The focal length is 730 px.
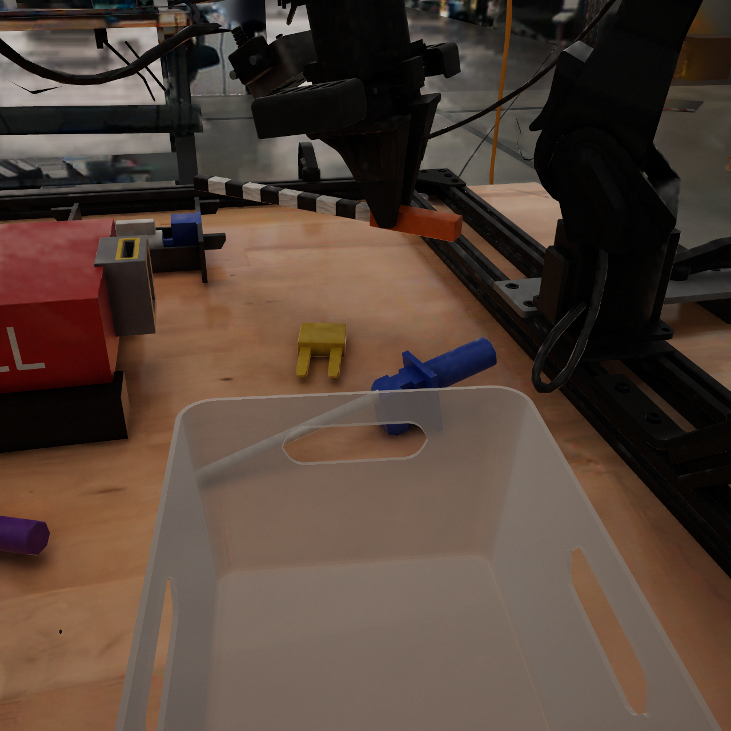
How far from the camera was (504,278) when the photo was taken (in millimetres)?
532

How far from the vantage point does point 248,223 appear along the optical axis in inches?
27.12

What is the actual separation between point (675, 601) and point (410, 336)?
0.248m

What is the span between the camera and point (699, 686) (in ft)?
0.861

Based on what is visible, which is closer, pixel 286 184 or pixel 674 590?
pixel 674 590

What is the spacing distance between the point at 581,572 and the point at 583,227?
0.594ft

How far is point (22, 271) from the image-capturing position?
1.275 feet

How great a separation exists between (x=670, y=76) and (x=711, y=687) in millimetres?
275

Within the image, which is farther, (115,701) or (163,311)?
(163,311)

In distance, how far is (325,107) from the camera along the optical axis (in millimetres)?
366

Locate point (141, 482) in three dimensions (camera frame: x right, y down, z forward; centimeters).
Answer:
(-10.9, 5.7, 35.6)

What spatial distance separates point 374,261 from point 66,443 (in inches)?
12.25

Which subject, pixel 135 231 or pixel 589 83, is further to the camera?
pixel 135 231

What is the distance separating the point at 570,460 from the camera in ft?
1.239

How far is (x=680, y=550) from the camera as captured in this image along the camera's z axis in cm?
32.2

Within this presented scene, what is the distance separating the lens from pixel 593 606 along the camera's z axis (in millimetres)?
294

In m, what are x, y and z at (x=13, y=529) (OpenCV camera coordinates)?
(-0.145, 0.068, 0.301)
